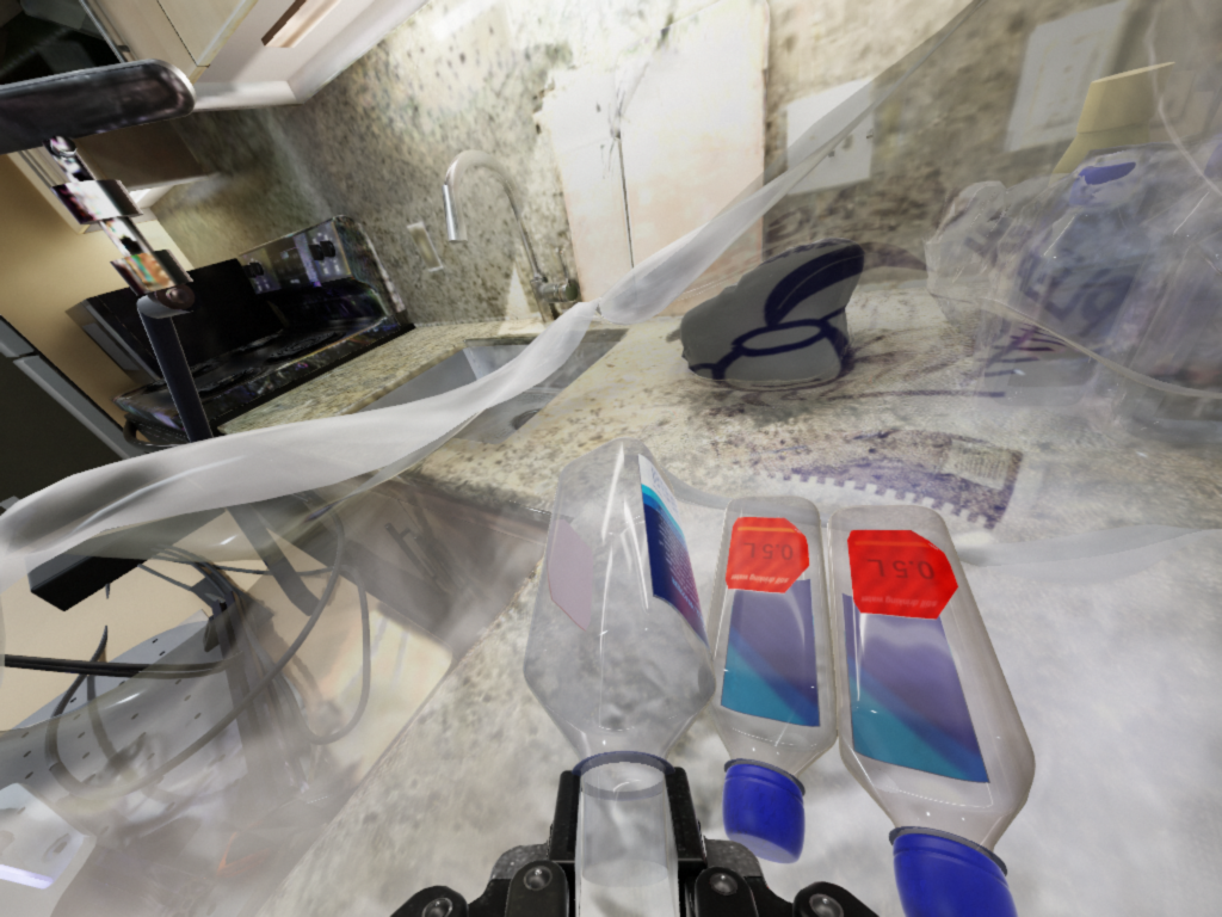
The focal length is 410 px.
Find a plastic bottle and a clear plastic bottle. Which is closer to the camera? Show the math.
Plastic bottle: pixel (937, 751), depth ≈ 14.6 cm
Clear plastic bottle: pixel (781, 561), depth ≈ 22.9 cm
Comparison: 14.6 < 22.9
Closer: plastic bottle
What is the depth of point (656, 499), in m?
0.198
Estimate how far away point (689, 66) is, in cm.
60.9
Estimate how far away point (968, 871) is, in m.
0.127
